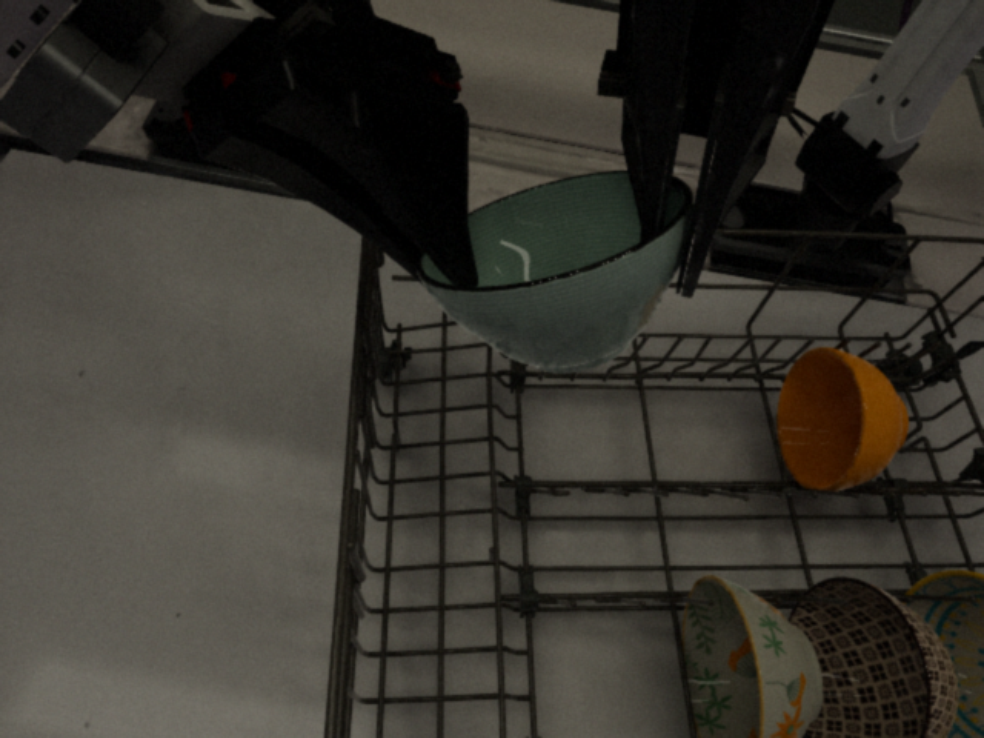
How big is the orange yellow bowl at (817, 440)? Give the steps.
Actual size ≈ 10.1 cm
Edge pixels: (842, 350), (842, 488)
Apparent size = 488 - 350 = 138 px
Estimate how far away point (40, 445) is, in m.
0.583
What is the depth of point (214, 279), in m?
0.681
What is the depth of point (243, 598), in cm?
53.2
